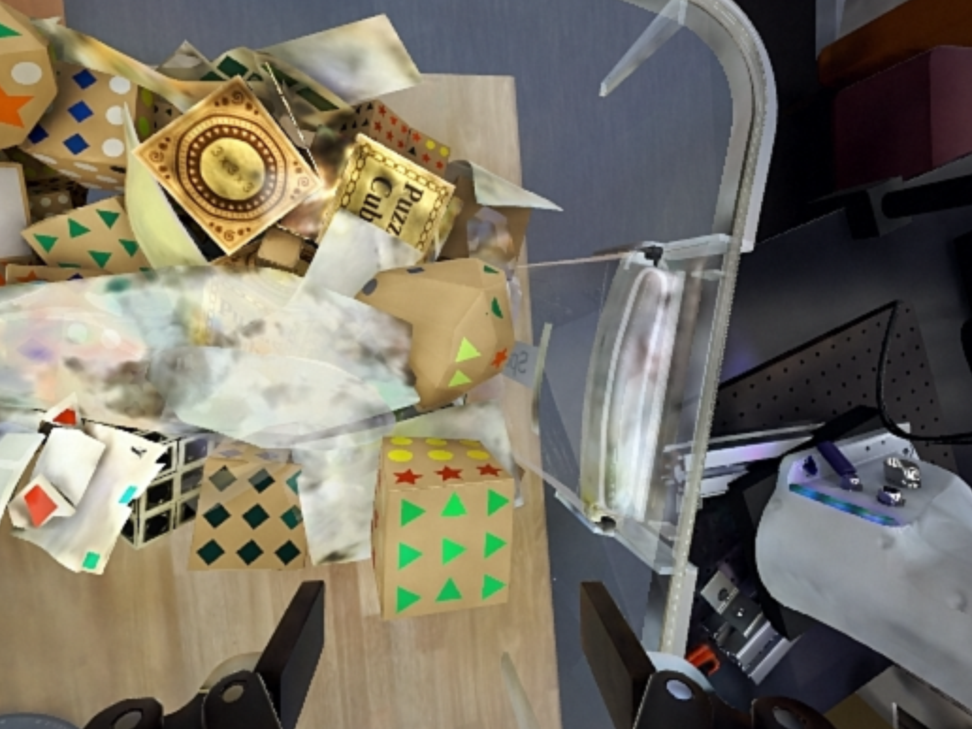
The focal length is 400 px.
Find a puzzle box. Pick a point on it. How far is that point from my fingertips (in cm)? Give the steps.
Where the fingertips would meet: at (451, 586), depth ≈ 14.3 cm
Puzzle box: at (194, 159), depth ≈ 18.2 cm
Forward = object depth − fingertip depth = 18.2 − 14.3 = 3.9 cm
Right of the fingertips ≈ -11.6 cm
Down from the fingertips ≈ -16.7 cm
Total distance = √(forward² + right² + down²) = √(3.9² + (-11.6)² + (-16.7)²) = 20.7 cm
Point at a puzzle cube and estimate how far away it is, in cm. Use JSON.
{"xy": [451, 496], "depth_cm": 16.7}
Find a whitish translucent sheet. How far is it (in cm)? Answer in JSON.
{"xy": [196, 383], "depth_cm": 19.2}
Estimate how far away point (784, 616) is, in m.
0.409
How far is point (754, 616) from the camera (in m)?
0.436
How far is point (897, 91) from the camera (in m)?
1.055
